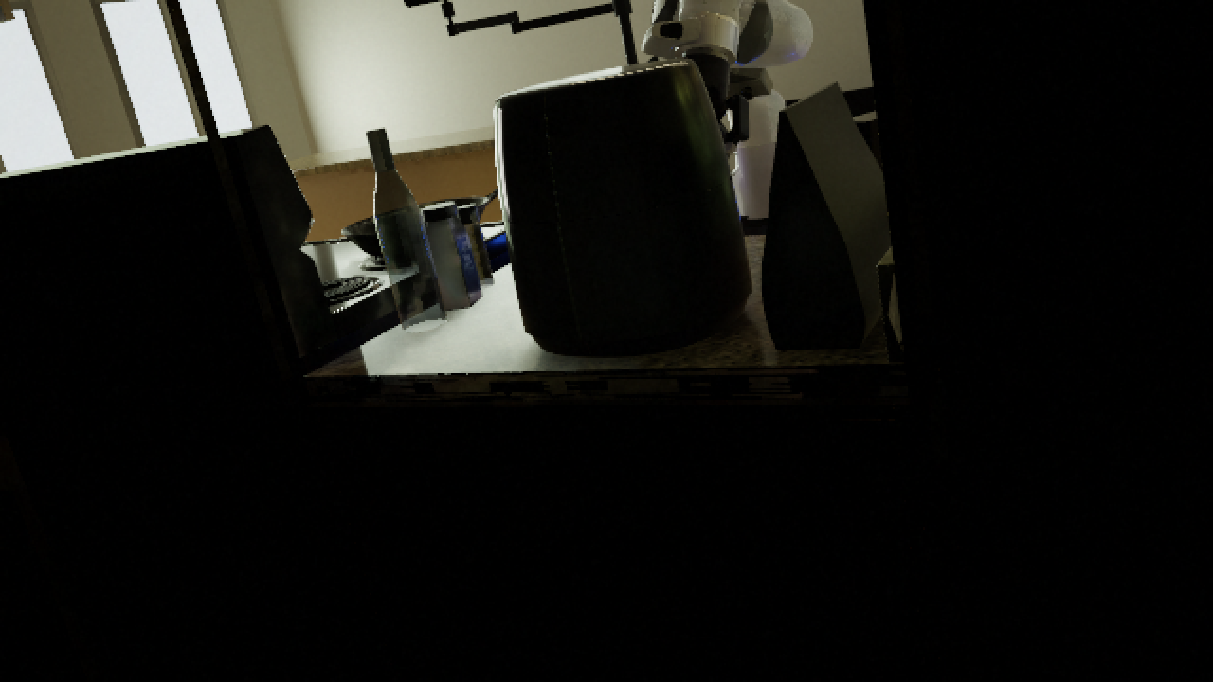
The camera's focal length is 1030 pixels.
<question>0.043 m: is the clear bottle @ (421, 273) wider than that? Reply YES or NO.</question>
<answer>YES</answer>
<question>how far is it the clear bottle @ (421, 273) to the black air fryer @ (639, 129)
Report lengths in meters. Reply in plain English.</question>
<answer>The distance of the clear bottle @ (421, 273) from the black air fryer @ (639, 129) is about 0.50 m.</answer>
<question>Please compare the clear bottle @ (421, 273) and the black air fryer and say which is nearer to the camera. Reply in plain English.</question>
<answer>For the clear bottle @ (421, 273) versus the black air fryer, closer to the camera is the black air fryer.</answer>
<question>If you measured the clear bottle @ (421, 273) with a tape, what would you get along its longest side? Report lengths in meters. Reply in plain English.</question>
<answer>End to end, the clear bottle @ (421, 273) spans about 0.24 m.</answer>
